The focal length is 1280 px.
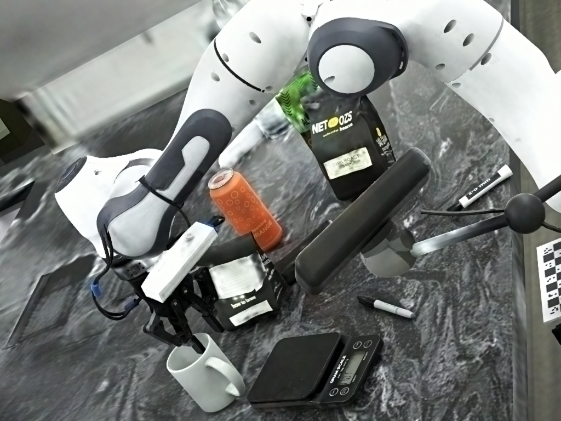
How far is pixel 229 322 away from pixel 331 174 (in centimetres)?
32.0

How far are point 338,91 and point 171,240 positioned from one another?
0.471 metres

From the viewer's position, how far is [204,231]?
73.35 inches

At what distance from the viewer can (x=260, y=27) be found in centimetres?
160.5

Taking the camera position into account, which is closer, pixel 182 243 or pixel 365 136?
pixel 182 243

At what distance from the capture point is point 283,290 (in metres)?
2.121

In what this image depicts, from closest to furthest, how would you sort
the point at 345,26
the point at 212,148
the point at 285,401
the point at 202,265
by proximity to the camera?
the point at 345,26, the point at 212,148, the point at 285,401, the point at 202,265

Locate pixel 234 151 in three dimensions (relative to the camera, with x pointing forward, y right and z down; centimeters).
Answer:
(263.0, -9.5, -12.2)

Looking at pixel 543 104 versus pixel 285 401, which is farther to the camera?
pixel 285 401

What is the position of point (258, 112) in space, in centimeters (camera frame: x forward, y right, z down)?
(168.6, -2.9, -12.9)

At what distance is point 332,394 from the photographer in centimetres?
181.4

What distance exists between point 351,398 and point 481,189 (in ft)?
1.403

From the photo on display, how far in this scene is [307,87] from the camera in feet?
7.421

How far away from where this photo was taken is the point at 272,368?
192.6 cm

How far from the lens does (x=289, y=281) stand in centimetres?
213.1

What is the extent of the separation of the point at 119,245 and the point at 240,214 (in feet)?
1.695

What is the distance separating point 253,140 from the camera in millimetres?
2646
